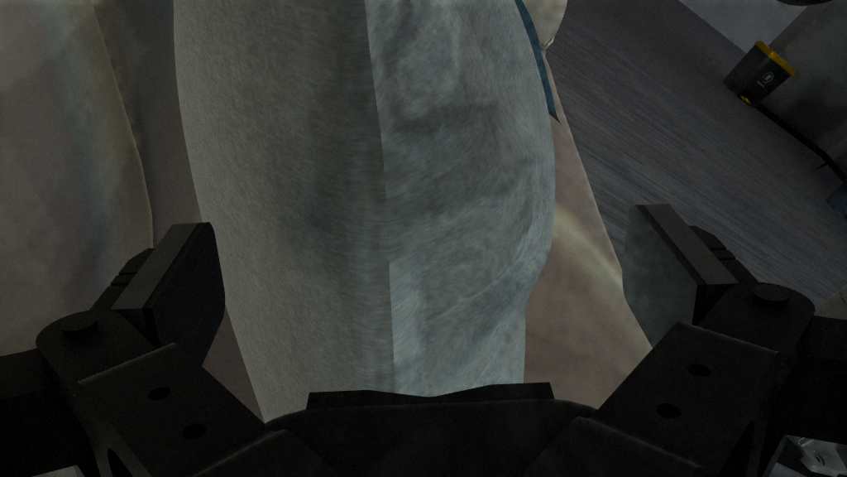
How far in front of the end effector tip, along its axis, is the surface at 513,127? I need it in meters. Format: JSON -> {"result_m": 0.010}
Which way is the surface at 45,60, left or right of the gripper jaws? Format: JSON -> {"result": "left"}
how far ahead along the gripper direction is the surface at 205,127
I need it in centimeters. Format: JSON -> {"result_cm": 3.4}
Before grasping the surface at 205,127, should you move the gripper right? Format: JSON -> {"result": false}
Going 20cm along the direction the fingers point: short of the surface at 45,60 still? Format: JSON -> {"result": false}
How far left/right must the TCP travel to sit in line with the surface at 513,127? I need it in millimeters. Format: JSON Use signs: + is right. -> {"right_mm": 20}
